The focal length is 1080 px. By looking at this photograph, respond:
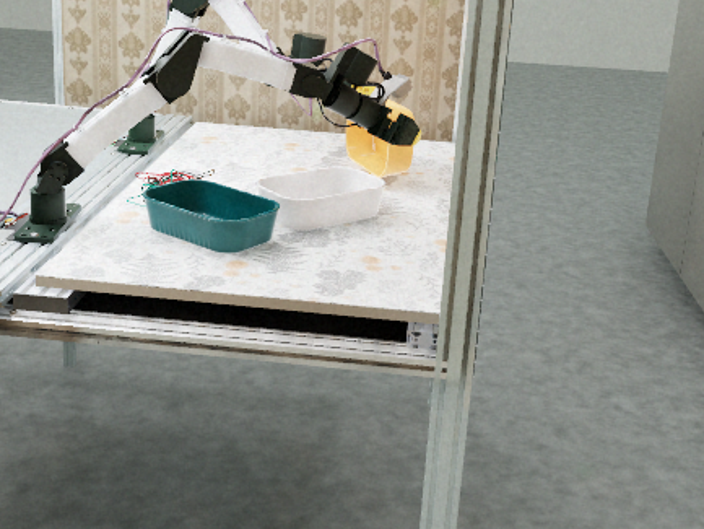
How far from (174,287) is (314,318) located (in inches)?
10.00

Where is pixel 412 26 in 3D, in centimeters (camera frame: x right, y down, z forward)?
(15.3, -60.5, 273.1)

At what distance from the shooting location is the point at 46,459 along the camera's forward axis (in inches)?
106.77

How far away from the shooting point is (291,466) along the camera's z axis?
2740 mm

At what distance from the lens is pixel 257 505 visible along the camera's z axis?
8.442 ft

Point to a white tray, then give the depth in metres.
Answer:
(355, 186), 2.232 metres

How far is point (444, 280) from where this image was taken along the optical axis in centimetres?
163.6

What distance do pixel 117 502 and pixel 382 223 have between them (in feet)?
3.216

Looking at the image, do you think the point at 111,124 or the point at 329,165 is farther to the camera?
the point at 329,165

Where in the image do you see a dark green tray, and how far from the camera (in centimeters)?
(213, 212), 209.3 centimeters

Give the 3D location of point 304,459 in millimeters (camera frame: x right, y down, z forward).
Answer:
(-120, 496, 2772)

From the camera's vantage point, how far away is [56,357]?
3237 millimetres

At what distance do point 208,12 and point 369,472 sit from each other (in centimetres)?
124.2

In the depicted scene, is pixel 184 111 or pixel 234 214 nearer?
pixel 234 214

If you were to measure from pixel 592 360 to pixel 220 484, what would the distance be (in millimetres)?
1341

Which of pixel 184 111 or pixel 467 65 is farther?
pixel 184 111

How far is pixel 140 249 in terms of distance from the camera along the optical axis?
191.5 centimetres

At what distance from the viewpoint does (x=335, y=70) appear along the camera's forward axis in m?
2.010

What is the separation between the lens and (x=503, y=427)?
2.981m
